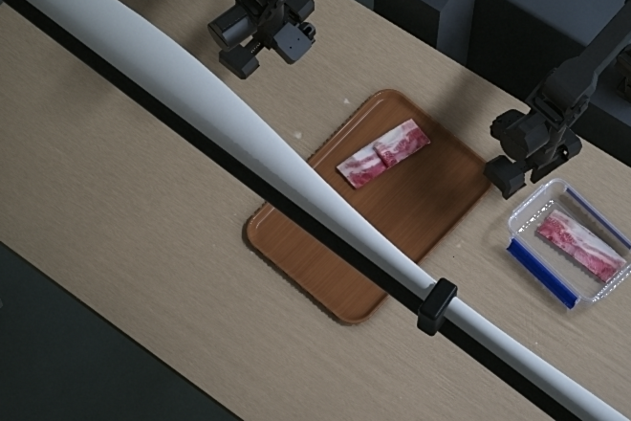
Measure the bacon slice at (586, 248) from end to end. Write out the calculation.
Actual span ≈ 15.1 cm
Edges: (546, 219), (616, 271)
Span in pixels = sqrt((616 - 546)^2 + (271 - 219)^2) = 87 px
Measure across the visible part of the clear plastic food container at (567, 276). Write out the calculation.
Actual span ≈ 21.5 cm
Edges: (522, 202), (614, 288)
Span in pixels = sqrt((614 - 522)^2 + (288 - 202)^2) = 126 px
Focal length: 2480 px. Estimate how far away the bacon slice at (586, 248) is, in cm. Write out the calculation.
Distance from the camera = focal length * actual span / span in pixels = 2480 * 15.1 / 87 = 430.4 cm
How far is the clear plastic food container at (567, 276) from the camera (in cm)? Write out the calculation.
Distance from the camera = focal length * actual span / span in pixels = 2480 * 21.5 / 126 = 423.2 cm
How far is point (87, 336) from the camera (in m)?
4.96
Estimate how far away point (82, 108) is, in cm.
434.7
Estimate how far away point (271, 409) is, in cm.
413.0
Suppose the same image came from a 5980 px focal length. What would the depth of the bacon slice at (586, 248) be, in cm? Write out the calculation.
Distance from the camera = focal length * actual span / span in pixels = 5980 * 15.1 / 87 = 1037.9 cm
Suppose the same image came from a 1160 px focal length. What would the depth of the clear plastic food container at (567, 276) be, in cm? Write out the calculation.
Distance from the camera = focal length * actual span / span in pixels = 1160 * 21.5 / 126 = 197.9 cm
